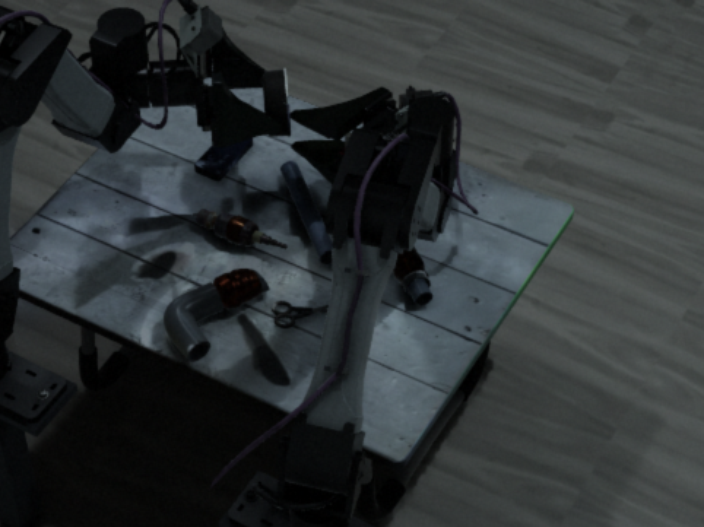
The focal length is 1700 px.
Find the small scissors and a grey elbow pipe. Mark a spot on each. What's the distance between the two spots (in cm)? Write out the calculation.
Small scissors: at (307, 311), depth ≈ 207.2 cm
Grey elbow pipe: at (240, 281), depth ≈ 205.8 cm
Difference across the image ≈ 8.9 cm
Depth difference = 207.2 - 205.8 = 1.4 cm
Distance = √(difference across the image² + depth difference²) = √(8.9² + 1.4²) = 9.0 cm
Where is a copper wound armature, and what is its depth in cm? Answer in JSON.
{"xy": [231, 225], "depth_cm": 213.2}
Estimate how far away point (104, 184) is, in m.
2.23
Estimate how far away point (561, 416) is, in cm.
234.7
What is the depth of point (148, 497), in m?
2.25
